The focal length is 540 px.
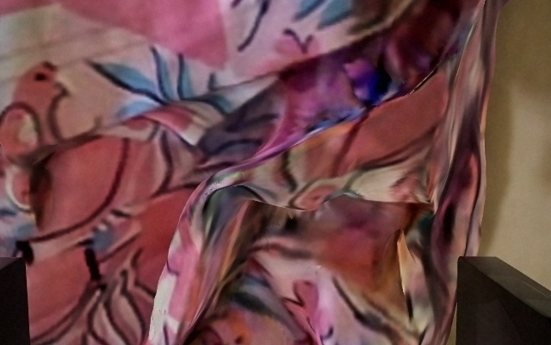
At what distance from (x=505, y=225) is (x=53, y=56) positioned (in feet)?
0.564

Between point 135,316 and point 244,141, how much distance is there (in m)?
0.059

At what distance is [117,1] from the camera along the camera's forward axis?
134 mm

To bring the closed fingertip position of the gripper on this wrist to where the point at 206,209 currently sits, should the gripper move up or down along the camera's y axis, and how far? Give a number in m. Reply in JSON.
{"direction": "up", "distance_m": 0.018}

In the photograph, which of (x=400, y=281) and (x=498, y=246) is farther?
(x=498, y=246)

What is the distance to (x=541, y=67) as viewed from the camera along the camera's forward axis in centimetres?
20.7

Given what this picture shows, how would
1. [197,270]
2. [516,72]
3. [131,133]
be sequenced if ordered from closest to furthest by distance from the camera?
[197,270]
[131,133]
[516,72]

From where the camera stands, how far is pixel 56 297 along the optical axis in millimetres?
151

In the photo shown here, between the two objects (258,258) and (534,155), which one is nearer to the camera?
(258,258)

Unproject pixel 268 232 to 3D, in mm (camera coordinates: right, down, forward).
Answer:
(-2, 17, 156)

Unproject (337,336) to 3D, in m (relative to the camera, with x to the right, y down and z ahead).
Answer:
(0.016, 0.043, 0.143)

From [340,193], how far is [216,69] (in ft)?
0.141

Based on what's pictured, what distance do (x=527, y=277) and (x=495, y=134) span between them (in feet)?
0.417

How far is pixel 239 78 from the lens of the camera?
0.132 metres

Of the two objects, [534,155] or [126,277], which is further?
[534,155]

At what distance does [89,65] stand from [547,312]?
116 mm

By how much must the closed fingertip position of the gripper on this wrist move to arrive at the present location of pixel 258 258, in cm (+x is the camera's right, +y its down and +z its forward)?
(0.2, -0.1, 3.6)

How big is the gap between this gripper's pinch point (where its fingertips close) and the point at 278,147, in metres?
0.033

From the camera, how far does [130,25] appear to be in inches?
5.35

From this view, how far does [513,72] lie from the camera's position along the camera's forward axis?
20.6 cm

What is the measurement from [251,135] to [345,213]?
3.6cm

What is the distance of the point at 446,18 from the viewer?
12.5 centimetres

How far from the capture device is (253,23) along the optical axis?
0.420 ft

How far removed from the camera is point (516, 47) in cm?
20.6

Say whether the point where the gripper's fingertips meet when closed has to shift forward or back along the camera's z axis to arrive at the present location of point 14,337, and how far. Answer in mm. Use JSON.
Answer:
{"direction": "back", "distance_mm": 19}

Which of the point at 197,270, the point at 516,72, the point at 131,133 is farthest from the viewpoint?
the point at 516,72

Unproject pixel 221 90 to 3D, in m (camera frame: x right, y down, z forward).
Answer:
(-0.014, -0.021, 0.138)
